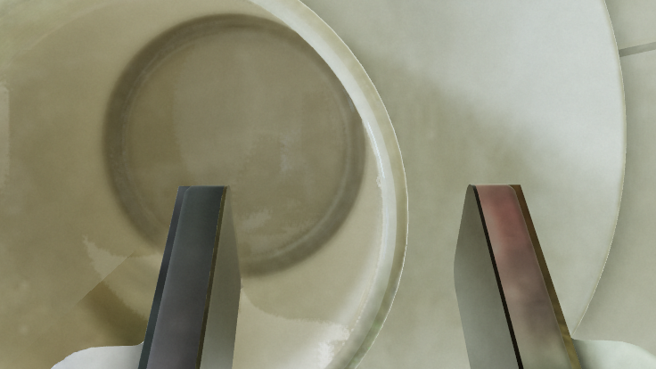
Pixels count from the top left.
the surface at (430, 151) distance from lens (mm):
212
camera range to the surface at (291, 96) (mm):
201
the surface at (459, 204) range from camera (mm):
212
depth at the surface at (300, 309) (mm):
163
